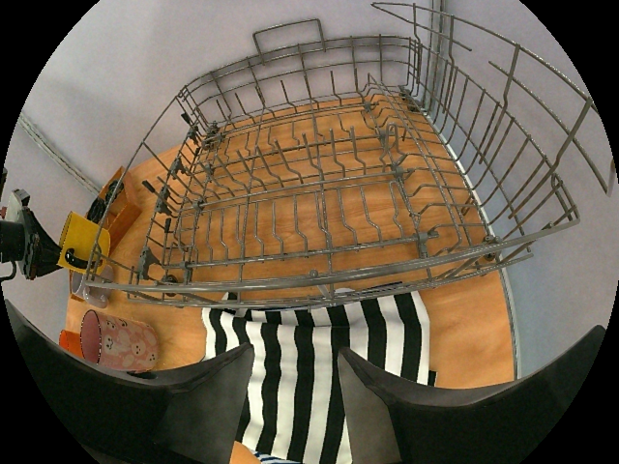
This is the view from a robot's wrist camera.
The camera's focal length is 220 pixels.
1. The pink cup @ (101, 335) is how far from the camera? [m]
The distance from the camera to the pink cup @ (101, 335) is 0.159 metres.
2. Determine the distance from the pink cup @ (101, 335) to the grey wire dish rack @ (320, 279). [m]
The 3D distance between the pink cup @ (101, 335) and the grey wire dish rack @ (320, 279) comes to 0.298 metres.
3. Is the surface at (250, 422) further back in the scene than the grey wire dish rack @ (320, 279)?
Yes
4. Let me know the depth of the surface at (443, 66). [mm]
The distance between the lens and the surface at (443, 66) is 306 millimetres.
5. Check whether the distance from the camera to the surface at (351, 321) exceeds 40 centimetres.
No
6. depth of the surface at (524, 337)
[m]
The surface at (524, 337) appears at a camera distance of 0.195 metres.
